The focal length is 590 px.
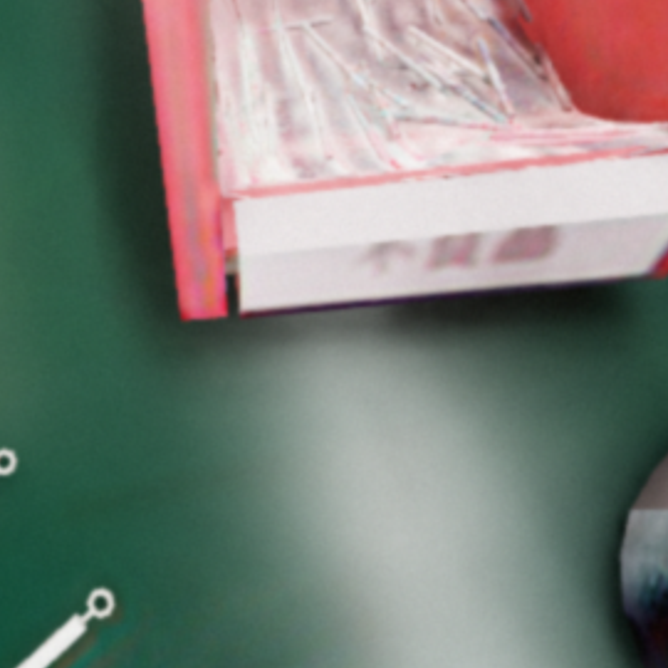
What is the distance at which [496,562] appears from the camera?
13.7 cm

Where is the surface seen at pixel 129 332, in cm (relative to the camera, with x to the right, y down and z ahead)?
(-4.9, -0.1, 13.3)

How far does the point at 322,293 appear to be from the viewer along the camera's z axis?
12.0 centimetres

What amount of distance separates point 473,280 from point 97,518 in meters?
0.091

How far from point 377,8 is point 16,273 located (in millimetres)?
114

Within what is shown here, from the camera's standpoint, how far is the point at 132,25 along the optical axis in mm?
153

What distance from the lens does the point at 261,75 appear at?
0.150 metres

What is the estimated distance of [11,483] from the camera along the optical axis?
0.119 meters

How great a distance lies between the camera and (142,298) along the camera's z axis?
0.443 ft

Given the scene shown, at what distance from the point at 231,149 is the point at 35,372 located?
2.67 inches

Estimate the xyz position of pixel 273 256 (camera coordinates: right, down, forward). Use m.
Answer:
(-0.013, -0.014, 0.108)

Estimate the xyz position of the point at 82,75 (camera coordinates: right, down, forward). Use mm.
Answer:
(-68, -71, 146)

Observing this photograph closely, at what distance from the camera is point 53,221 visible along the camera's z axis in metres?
0.135

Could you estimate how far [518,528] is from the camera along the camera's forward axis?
140 millimetres

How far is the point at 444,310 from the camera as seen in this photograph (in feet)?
0.489
